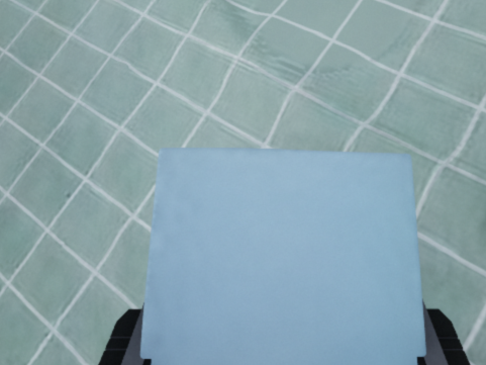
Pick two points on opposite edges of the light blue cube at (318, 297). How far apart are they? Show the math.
Physical span ≈ 6.8 cm
Edges: (145, 291), (422, 301)
Span in pixels = √((422 - 145)² + (301 - 291)²) = 277 px
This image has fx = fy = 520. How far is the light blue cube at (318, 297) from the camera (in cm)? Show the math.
Distance from the camera = focal length × physical span / span in pixels = 520 × 6.8 / 277 = 12.8 cm
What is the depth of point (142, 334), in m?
0.124
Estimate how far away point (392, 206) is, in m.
0.137
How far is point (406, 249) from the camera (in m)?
0.133
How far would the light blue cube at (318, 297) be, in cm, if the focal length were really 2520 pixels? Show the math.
Distance from the camera = focal length × physical span / span in pixels = 2520 × 6.8 / 277 = 61.9 cm
